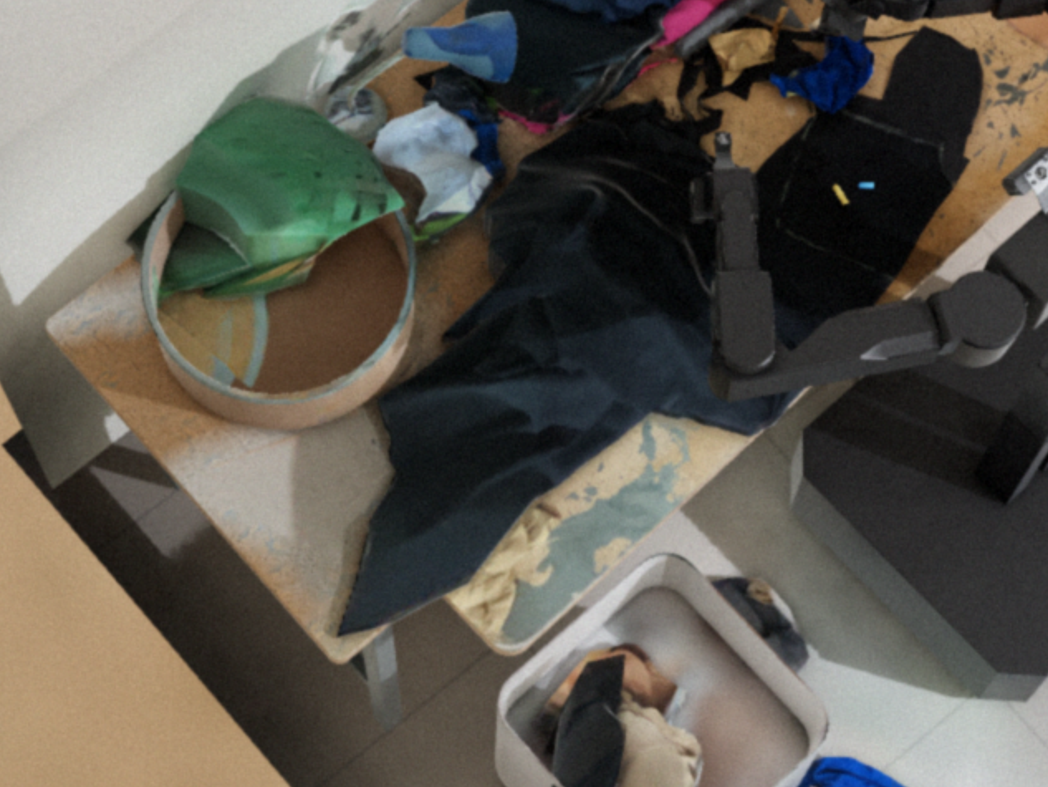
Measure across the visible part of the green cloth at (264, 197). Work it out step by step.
Actual size ≈ 40.8 cm
Edge pixels: (160, 276), (348, 134)
Size in pixels = √((348 - 160)² + (276 - 134)²) = 236 px
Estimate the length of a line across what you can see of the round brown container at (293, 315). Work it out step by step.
Actual size ≈ 43.3 cm
Edge pixels: (144, 303), (411, 325)
Size in pixels = √((411 - 144)² + (325 - 303)²) = 268 px
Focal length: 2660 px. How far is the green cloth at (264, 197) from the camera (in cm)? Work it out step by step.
Depth = focal length · actual size / size in pixels = 2660 · 40.8 / 236 = 459.9 cm
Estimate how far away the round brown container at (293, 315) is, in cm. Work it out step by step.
Depth = focal length · actual size / size in pixels = 2660 · 43.3 / 268 = 429.8 cm
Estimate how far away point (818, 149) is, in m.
4.508
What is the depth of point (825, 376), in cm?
398.0
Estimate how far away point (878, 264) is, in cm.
441.9
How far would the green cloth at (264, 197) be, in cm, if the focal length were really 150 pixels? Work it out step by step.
Depth = focal length · actual size / size in pixels = 150 · 40.8 / 236 = 25.9 cm
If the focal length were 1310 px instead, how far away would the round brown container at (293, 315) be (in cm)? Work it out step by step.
Depth = focal length · actual size / size in pixels = 1310 · 43.3 / 268 = 211.7 cm
